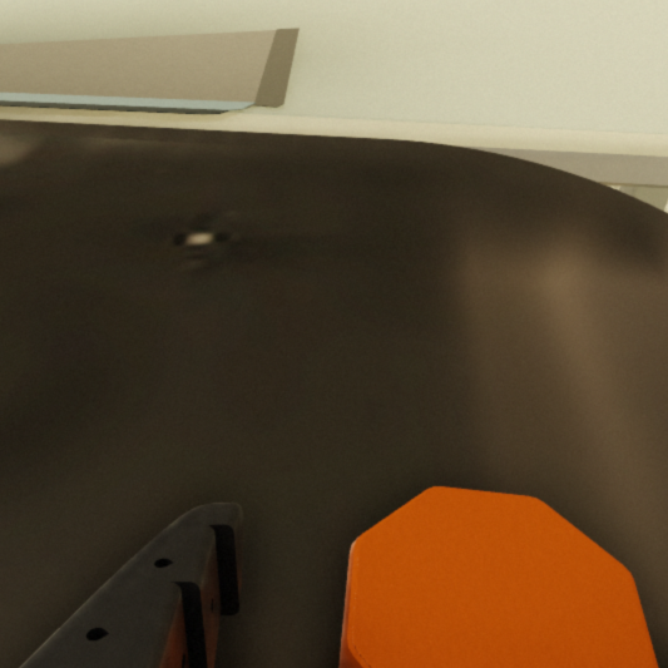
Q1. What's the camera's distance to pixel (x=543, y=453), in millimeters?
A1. 112

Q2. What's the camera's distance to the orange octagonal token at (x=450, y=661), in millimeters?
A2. 63

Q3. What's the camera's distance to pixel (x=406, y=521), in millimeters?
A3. 75

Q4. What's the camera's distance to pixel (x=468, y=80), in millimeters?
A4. 252

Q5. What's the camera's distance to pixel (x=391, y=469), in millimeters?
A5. 107

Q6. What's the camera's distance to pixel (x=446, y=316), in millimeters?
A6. 139

